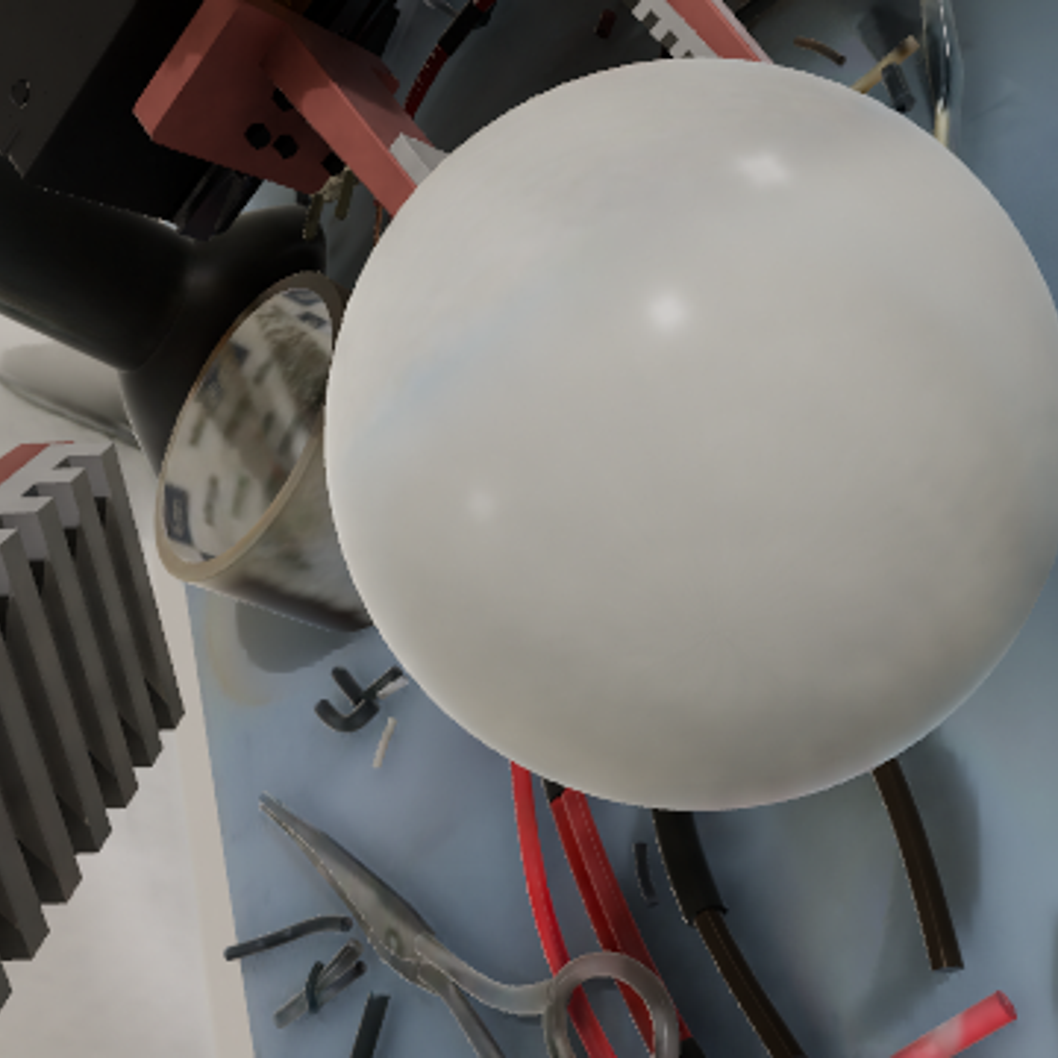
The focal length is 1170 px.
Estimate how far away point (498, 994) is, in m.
0.219
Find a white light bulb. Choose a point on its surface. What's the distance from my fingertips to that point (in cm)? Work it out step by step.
Where the fingertips would meet: at (685, 560), depth ≈ 7.5 cm
White light bulb: at (724, 357), depth ≈ 6.7 cm
Ahead = object depth - fingertip depth = 6.7 - 7.5 = -0.8 cm
Right of the fingertips ≈ 0.2 cm
Down from the fingertips ≈ -1.2 cm
Total distance = √(ahead² + right² + down²) = √((-0.8)² + 0.2² + (-1.2)²) = 1.5 cm
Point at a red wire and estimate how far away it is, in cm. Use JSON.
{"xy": [530, 847], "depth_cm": 23.4}
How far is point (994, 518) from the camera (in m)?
0.074
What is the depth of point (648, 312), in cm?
6.8
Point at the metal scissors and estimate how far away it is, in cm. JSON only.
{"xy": [407, 936], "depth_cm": 24.8}
